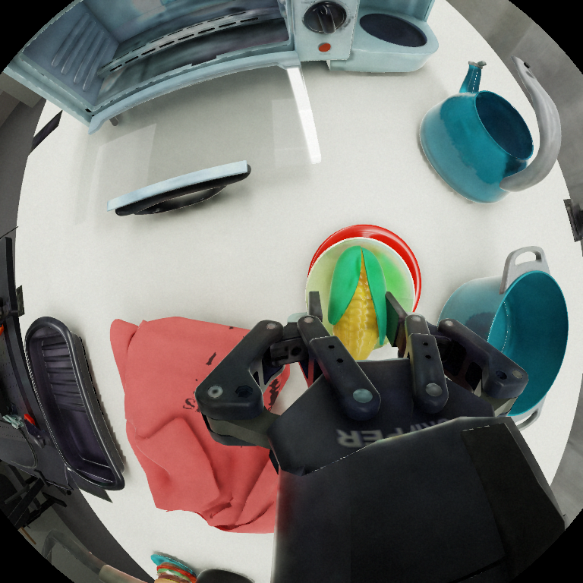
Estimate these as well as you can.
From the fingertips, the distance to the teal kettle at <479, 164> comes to 6.7 inches.
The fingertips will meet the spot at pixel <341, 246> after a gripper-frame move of 0.2 inches left, 1.4 inches up and 0.8 inches forward.
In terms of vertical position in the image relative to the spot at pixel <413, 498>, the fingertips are further up.
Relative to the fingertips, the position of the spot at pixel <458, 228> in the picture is higher.
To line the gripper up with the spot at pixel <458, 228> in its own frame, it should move 4.8 inches right and 2.0 inches up.
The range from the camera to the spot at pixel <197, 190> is 7.3 inches.
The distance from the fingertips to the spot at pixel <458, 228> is 5.8 inches.
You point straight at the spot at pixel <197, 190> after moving 4.7 inches left and 3.0 inches up.
